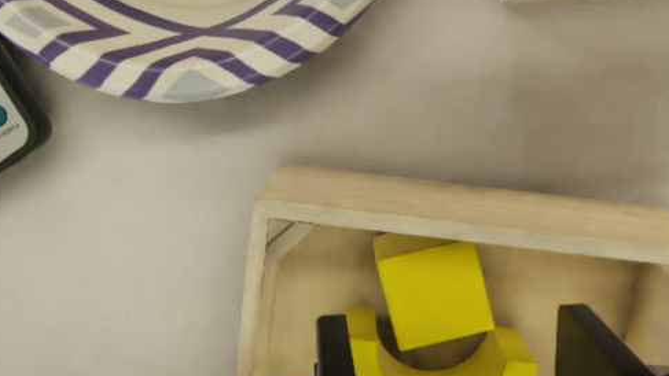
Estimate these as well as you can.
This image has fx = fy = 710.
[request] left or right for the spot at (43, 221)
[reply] left
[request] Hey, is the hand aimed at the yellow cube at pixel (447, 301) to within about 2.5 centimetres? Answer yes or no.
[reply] Yes
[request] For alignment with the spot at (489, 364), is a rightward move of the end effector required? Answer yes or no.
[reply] Yes
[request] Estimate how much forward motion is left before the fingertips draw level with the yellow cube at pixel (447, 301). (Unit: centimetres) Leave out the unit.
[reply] 4.6
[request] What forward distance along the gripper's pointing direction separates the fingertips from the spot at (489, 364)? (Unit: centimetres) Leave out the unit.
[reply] 5.6
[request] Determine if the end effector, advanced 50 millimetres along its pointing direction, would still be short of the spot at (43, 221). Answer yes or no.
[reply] Yes
